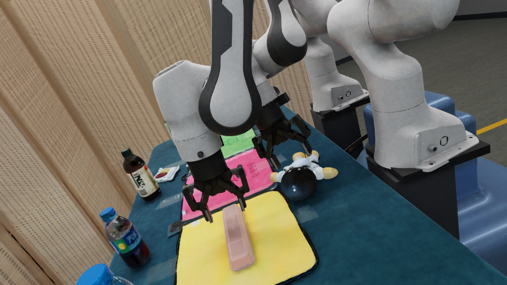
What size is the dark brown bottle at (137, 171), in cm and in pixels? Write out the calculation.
Actual span: about 16.7 cm
Edge pixels: (128, 155), (154, 198)
Span in pixels = sqrt((154 - 128)^2 + (198 - 155)^2) = 50 px
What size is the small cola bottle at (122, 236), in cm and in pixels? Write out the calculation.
Actual span: about 13.4 cm
Edge pixels: (111, 219), (142, 265)
Span in pixels = sqrt((142 - 111)^2 + (265 - 219)^2) = 55 px
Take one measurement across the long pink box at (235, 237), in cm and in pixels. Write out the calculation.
Actual span: about 5.2 cm
Edge pixels: (225, 240), (248, 234)
Span in pixels = sqrt((248 - 225)^2 + (240 - 234)^2) = 24 px
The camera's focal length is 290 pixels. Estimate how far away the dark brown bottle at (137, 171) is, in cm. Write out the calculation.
Depth = focal length * actual span / span in pixels = 290 * 16.7 / 50 = 96.9 cm
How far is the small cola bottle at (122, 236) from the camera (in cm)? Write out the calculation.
Depth = focal length * actual span / span in pixels = 290 * 13.4 / 55 = 70.7 cm
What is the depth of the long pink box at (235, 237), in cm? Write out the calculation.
Depth = focal length * actual span / span in pixels = 290 * 5.2 / 24 = 62.8 cm
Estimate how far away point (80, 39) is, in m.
1.63
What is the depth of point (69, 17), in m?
1.59
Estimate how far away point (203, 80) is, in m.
0.52
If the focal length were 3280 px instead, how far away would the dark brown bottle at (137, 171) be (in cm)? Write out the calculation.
Depth = focal length * actual span / span in pixels = 3280 * 16.7 / 50 = 1095.5 cm
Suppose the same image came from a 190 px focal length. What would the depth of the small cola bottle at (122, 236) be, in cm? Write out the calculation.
Depth = focal length * actual span / span in pixels = 190 * 13.4 / 55 = 46.3 cm
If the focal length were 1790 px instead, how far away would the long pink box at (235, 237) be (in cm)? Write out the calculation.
Depth = focal length * actual span / span in pixels = 1790 * 5.2 / 24 = 387.8 cm
